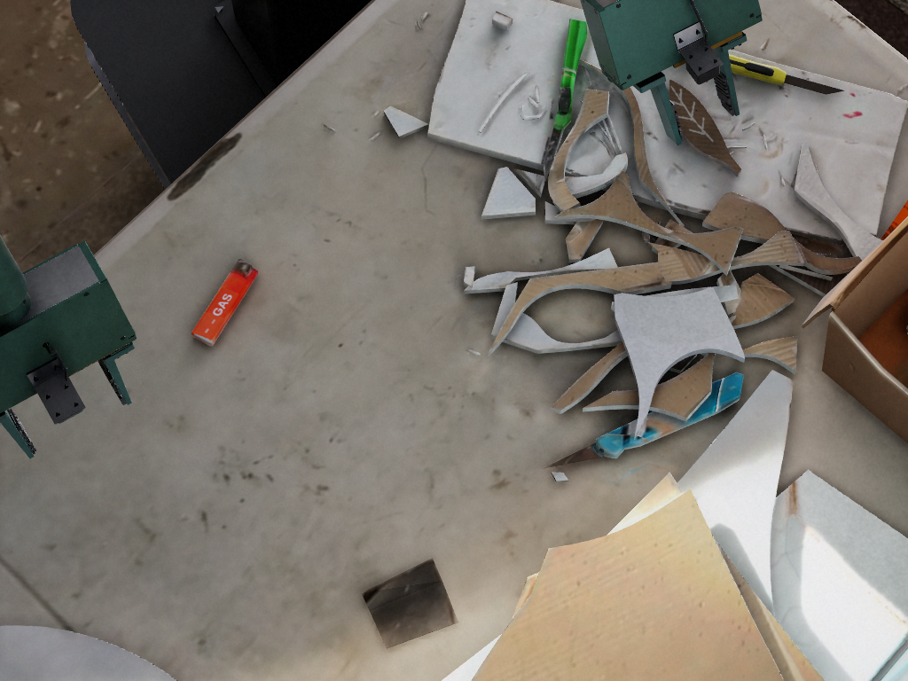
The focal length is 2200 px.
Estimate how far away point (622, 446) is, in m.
2.01
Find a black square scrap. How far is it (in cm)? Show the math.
Location: (425, 596)
Opposite edges: (374, 620), (446, 589)
Size in pixels = √((446 - 374)² + (620 - 589)²) = 78 px
Actual size ≈ 7.0 cm
Distance from the camera = focal length × actual size / size in pixels = 2200 × 7.0 / 78 = 197.4 cm
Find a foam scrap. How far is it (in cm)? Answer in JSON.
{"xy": [642, 277], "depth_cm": 206.6}
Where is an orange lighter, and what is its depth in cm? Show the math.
Location: (216, 314)
Opposite edges: (200, 341), (250, 263)
Size in pixels = √((250 - 200)² + (341 - 263)²) = 93 px
Actual size ≈ 8.8 cm
Distance from the camera = focal length × actual size / size in pixels = 2200 × 8.8 / 93 = 208.2 cm
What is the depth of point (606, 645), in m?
1.91
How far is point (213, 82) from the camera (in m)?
2.57
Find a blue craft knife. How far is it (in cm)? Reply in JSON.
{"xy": [618, 442], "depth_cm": 201.4}
